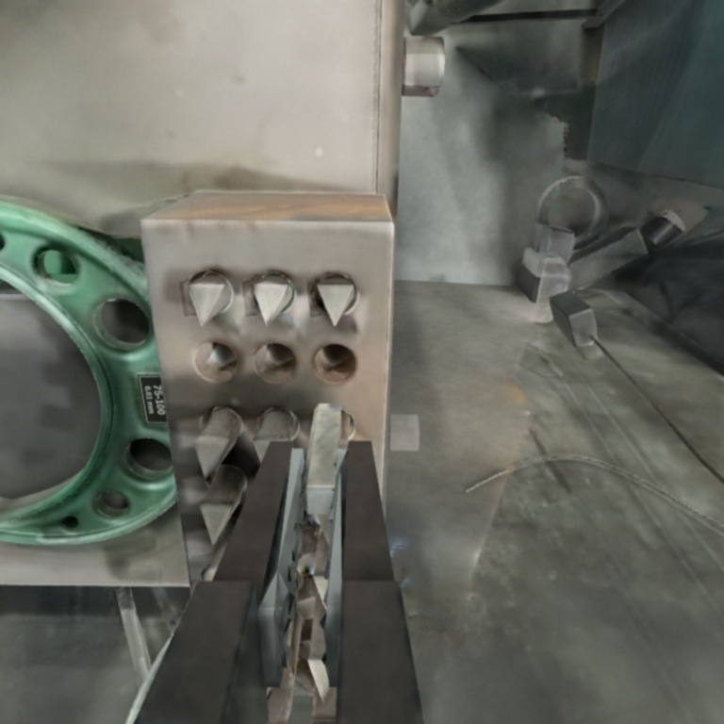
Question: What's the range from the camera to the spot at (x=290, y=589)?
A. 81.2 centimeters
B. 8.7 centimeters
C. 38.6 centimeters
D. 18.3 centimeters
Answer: B. 8.7 centimeters

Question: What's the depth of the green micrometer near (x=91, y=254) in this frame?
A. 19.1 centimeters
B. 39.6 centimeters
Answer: A. 19.1 centimeters

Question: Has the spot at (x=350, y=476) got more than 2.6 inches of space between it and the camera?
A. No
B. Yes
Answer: B. Yes

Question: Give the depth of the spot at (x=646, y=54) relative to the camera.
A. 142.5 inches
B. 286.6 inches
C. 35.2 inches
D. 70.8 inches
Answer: C. 35.2 inches

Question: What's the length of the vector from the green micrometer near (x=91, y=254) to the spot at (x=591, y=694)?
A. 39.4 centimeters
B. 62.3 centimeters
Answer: A. 39.4 centimeters

